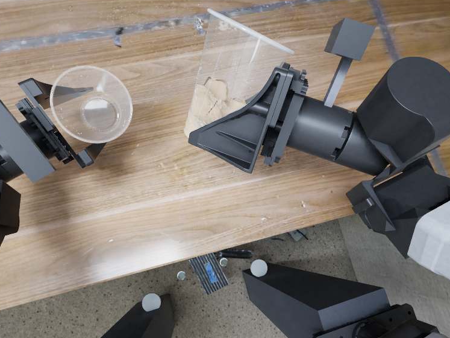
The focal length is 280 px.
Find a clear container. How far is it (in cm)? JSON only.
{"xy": [108, 115], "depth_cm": 46.9}
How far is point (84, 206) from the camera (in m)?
0.487
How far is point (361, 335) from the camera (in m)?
0.474
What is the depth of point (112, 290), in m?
1.265
